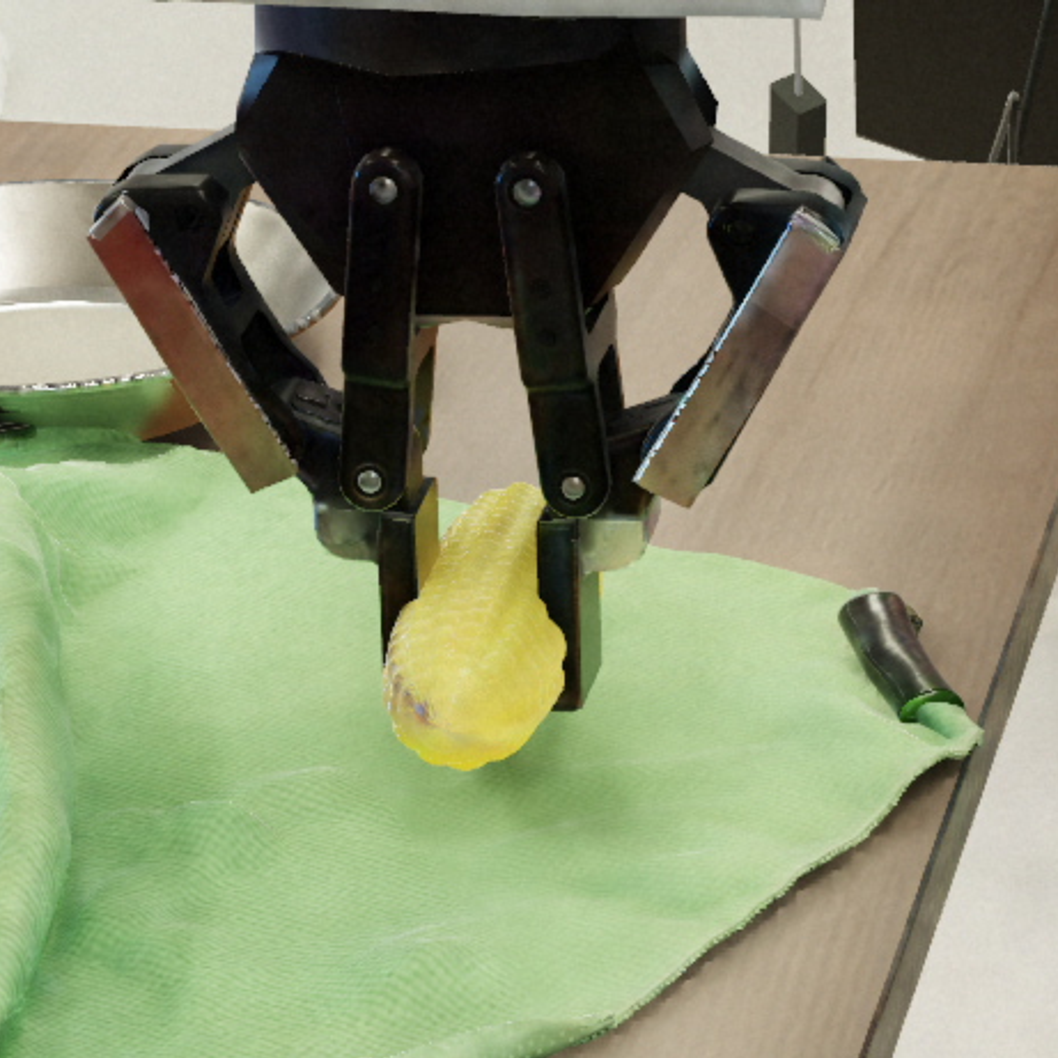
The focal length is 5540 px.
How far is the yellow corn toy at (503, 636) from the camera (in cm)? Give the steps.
Physical span ≈ 2.9 cm
Edges: (420, 590), (561, 669)
Apparent span = √((561 - 420)² + (669 - 590)²) = 162 px
Depth = focal length · physical span / apparent span = 5540 · 2.9 / 162 = 99.2 cm
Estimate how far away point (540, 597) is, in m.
0.990
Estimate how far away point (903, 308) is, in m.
1.242
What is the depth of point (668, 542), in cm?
112.1
